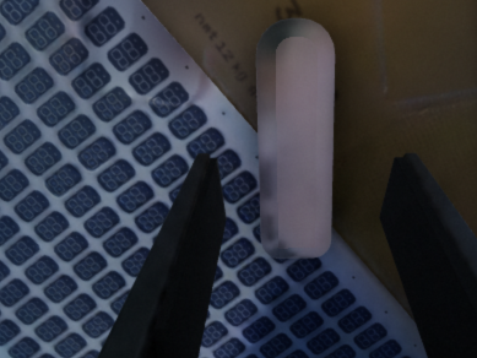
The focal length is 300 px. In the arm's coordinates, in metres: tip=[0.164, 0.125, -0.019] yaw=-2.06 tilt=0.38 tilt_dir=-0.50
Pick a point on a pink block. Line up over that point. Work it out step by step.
Pink block: pixel (294, 117)
Spot straight below the gripper: (302, 175)
Gap right in the image: about -0.003 m
Gap up in the image: about 0.023 m
Image right, in the arm's axes = (cos(yaw), sin(yaw)) = (cos(-2.06), sin(-2.06)) = (-0.470, -0.883)
Image up, in the arm's axes = (-sin(yaw), cos(yaw)) = (0.883, -0.470)
Move = gap right * image right + gap up * image up = -0.003 * (-0.470, -0.883) + 0.023 * (0.883, -0.470) = (0.022, -0.008) m
Goal = tip + move = (0.164, 0.125) + (0.022, -0.008) = (0.186, 0.117) m
Length of the move = sqrt(0.022^2 + (-0.008)^2) = 0.023 m
Lined up already (within 0.02 m)? 0.023 >= 0.02, so no
